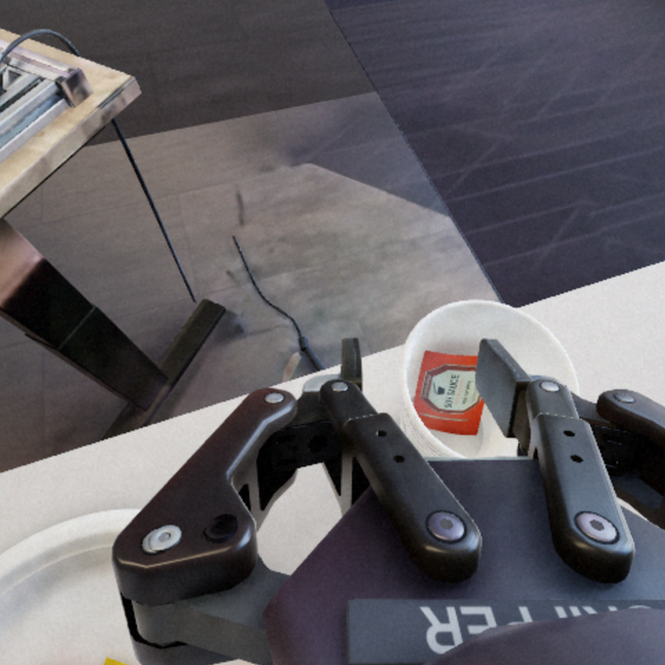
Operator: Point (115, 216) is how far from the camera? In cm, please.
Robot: 150.7
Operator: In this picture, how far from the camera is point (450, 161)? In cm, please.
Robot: 161.8
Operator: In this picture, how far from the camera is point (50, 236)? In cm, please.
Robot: 147.3
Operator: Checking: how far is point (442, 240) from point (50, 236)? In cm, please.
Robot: 135.1
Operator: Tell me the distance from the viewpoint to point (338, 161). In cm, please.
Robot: 162.1
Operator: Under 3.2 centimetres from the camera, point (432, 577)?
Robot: No
